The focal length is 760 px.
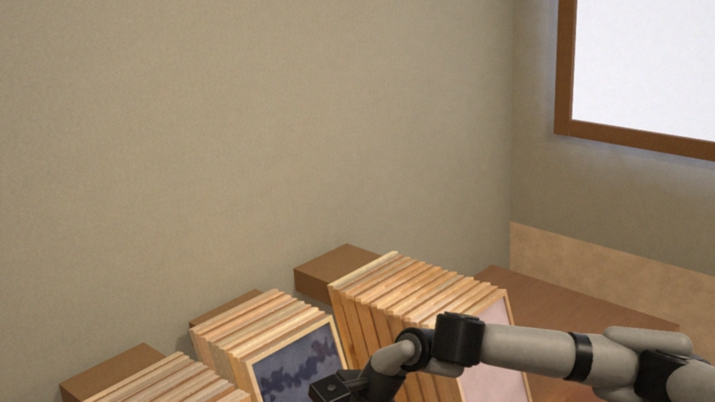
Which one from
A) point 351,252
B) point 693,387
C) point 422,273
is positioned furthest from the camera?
point 351,252

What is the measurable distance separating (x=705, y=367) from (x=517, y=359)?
224 millimetres

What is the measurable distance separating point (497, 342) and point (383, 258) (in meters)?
0.72

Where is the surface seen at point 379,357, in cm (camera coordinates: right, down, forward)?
(2.9, 20.9, 101.1)

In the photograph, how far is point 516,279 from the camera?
216.3 centimetres

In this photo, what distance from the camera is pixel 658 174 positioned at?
6.308 feet

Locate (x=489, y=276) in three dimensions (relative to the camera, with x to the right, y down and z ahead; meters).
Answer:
(0.380, 0.218, 2.189)

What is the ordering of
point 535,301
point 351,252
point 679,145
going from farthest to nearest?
point 535,301 > point 679,145 > point 351,252

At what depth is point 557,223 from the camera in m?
2.18

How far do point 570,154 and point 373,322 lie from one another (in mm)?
886

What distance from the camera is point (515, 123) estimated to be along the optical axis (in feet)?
7.14

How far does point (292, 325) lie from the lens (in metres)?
1.44

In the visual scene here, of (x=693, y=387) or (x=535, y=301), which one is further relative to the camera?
(x=535, y=301)

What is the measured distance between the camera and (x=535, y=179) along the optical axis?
7.177 feet

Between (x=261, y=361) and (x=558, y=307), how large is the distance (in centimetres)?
96.1

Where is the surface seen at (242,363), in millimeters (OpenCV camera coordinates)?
(-202, 287, 1334)

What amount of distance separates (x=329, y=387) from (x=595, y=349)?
34.6cm

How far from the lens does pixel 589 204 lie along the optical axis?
2.09 meters

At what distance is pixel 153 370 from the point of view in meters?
1.32

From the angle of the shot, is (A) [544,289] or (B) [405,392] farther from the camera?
(A) [544,289]

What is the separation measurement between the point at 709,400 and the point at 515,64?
54.43 inches

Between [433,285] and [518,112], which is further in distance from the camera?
[518,112]

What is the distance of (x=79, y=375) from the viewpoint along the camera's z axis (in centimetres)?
132.5
